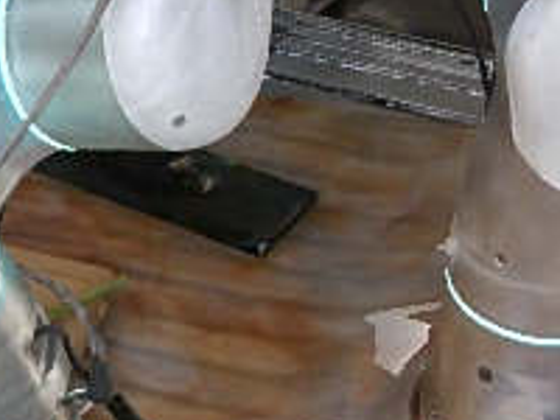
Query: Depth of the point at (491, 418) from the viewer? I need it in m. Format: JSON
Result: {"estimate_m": 1.67}
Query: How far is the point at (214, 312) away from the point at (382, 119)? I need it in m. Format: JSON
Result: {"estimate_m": 0.29}
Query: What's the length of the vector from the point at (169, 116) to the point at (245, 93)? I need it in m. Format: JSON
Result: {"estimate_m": 0.05}
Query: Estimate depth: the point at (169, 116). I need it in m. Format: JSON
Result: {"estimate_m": 1.10}
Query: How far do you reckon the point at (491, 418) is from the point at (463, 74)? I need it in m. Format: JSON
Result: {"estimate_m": 0.55}
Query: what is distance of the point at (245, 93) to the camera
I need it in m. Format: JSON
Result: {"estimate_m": 1.13}
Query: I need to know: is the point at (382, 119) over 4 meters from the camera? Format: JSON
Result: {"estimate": false}
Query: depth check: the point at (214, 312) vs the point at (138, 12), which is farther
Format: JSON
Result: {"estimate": "point at (214, 312)"}
